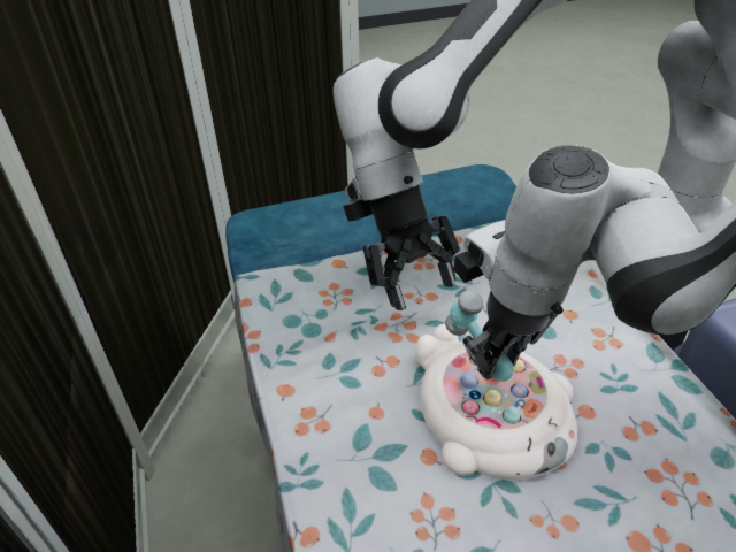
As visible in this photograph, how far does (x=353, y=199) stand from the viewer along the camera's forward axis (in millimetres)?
915

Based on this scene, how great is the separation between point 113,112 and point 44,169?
230 mm

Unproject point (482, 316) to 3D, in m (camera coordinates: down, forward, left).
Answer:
(0.070, 1.050, -0.195)

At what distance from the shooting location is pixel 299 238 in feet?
4.020

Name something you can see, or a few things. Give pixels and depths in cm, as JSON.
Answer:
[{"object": "light blue toy hammer", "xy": [470, 303], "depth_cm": 83.0}]

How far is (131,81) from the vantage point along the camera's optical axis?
1.330m

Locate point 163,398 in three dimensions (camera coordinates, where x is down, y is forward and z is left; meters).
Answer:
(0.334, 1.674, 0.556)

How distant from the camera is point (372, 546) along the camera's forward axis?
75.1cm

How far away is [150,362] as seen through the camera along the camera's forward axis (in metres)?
1.582

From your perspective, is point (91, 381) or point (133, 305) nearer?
point (91, 381)

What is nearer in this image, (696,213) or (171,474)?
(696,213)

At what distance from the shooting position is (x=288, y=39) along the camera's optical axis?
65.85 inches

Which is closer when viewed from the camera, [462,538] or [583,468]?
[462,538]

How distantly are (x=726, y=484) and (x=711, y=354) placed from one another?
0.312m

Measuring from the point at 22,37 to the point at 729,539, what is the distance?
4.194ft

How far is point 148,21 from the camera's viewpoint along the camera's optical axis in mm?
1359

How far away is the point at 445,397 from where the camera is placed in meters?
0.859

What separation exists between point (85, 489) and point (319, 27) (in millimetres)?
1289
